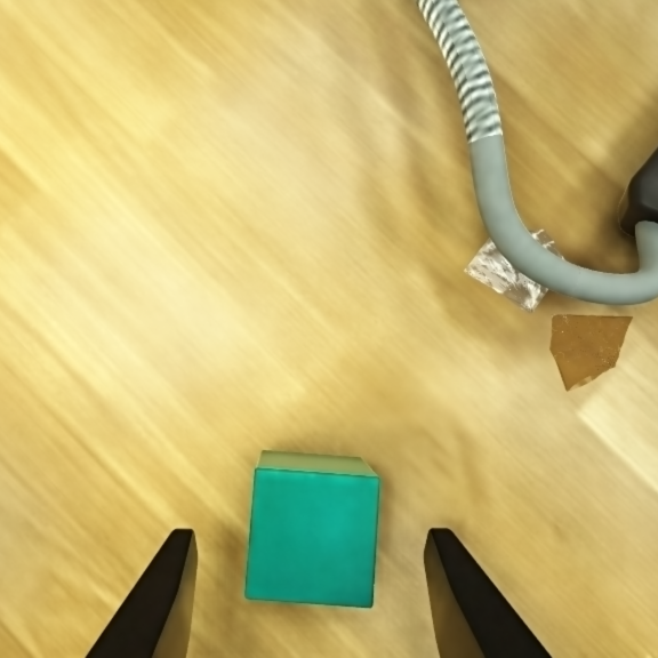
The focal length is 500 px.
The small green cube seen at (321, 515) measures 2.5 cm across.
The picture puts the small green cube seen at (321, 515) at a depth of 10.0 cm.
